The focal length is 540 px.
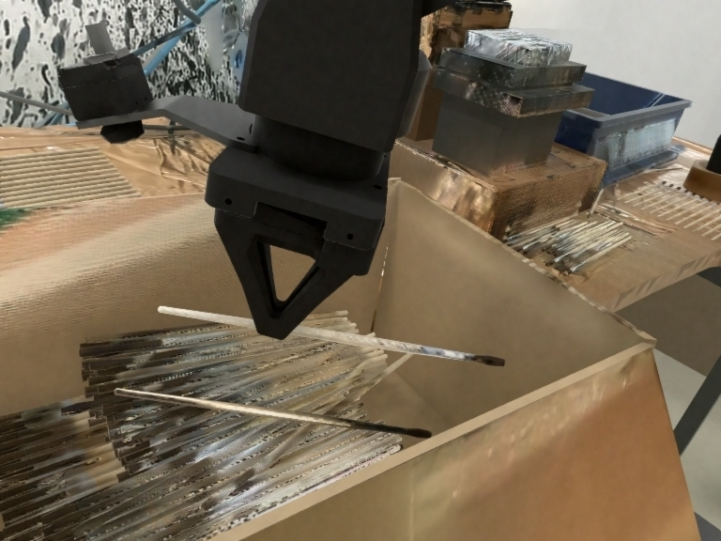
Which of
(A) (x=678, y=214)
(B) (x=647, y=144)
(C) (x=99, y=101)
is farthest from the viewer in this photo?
(B) (x=647, y=144)

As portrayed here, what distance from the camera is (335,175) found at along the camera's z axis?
211 mm

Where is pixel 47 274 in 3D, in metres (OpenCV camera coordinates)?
(-0.169, 0.002, 0.292)

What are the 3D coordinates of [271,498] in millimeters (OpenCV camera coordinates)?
(-44, 114, 272)

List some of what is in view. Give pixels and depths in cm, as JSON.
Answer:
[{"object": "white stained block", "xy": [506, 43], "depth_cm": 60.7}, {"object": "brush", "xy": [296, 351], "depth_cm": 35.6}]

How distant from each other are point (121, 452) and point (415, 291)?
21.4 centimetres

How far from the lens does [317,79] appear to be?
182 mm

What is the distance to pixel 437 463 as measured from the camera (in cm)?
18.8

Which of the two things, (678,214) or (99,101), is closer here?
(99,101)

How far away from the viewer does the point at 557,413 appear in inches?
8.70

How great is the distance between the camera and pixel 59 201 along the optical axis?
0.602 meters

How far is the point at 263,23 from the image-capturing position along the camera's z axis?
17.4cm

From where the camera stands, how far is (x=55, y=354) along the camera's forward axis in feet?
1.045

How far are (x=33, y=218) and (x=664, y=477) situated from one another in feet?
1.084

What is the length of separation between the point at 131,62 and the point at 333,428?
0.222 metres

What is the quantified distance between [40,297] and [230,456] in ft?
0.445

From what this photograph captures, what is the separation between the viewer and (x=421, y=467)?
184mm

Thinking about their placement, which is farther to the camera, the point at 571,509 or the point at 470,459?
the point at 571,509
